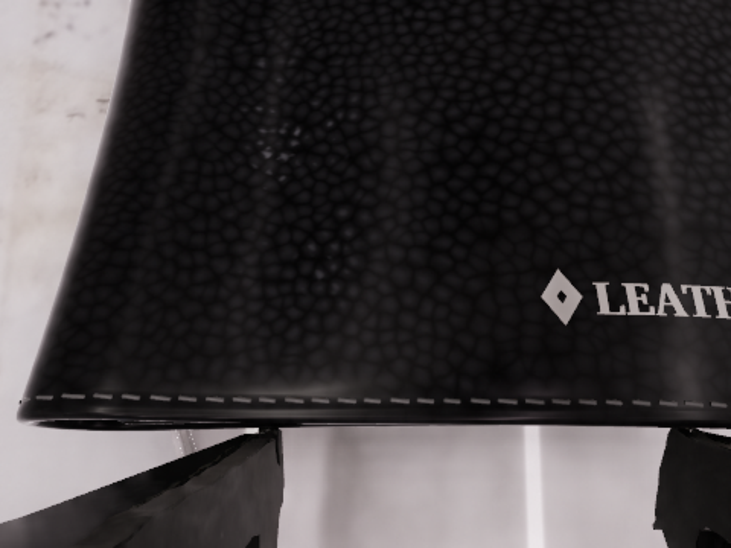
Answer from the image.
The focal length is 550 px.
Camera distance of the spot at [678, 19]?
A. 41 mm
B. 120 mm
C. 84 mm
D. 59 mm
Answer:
C
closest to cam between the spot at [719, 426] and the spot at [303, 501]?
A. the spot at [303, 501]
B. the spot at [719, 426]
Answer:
B
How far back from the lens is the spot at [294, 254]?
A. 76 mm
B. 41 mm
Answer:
A
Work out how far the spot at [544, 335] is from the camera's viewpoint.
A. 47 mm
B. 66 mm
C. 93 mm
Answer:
B
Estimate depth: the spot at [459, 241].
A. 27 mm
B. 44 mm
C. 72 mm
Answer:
C
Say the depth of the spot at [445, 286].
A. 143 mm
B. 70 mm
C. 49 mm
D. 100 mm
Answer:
B
